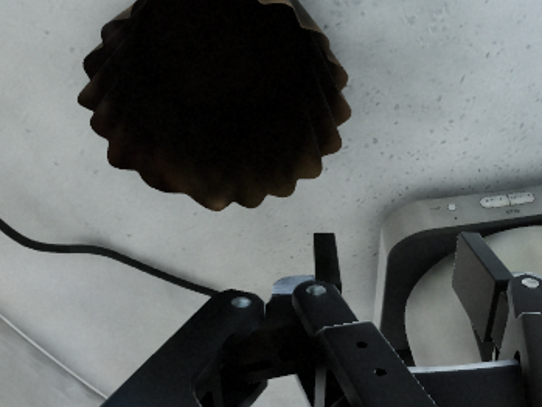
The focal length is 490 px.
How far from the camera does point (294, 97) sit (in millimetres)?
264

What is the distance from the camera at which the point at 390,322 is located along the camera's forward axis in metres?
0.387

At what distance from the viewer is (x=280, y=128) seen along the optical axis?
0.264 m

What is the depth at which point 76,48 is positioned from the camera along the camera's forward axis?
247 millimetres

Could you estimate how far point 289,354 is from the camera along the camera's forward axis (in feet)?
0.396

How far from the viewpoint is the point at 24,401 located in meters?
0.472

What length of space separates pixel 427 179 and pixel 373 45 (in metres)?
0.114

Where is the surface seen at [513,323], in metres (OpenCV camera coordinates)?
(0.057, 0.029, 0.104)

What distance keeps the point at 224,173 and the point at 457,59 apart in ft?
0.474

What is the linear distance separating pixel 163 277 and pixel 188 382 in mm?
316

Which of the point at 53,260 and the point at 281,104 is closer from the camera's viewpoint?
the point at 281,104

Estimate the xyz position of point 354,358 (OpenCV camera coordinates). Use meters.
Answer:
(0.015, 0.029, 0.088)

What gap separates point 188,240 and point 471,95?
0.225 meters

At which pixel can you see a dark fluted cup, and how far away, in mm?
(235, 121), 278 mm

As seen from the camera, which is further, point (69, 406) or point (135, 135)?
point (69, 406)

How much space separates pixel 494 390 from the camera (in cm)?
8.3

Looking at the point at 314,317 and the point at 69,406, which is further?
the point at 69,406

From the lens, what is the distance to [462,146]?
301 mm
